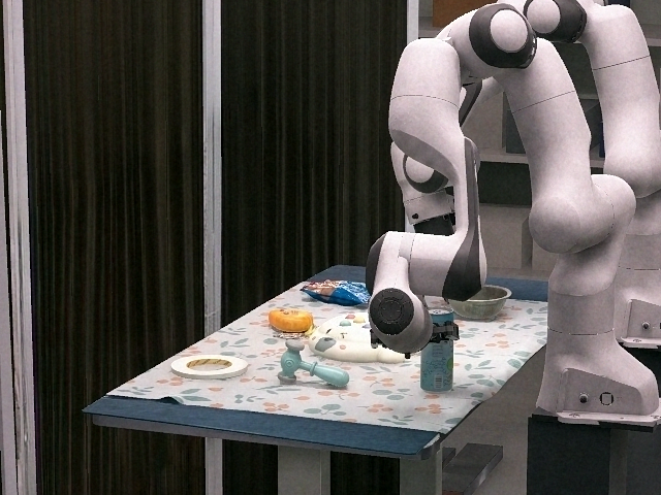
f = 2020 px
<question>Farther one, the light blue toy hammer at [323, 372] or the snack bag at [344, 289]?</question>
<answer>snack bag</answer>
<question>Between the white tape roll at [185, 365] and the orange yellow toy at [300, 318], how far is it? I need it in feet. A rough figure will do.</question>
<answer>1</answer>
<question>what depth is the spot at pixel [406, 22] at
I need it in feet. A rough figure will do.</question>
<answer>15</answer>
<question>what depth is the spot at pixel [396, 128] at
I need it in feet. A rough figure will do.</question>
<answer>10</answer>
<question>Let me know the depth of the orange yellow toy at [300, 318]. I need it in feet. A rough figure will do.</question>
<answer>13</answer>
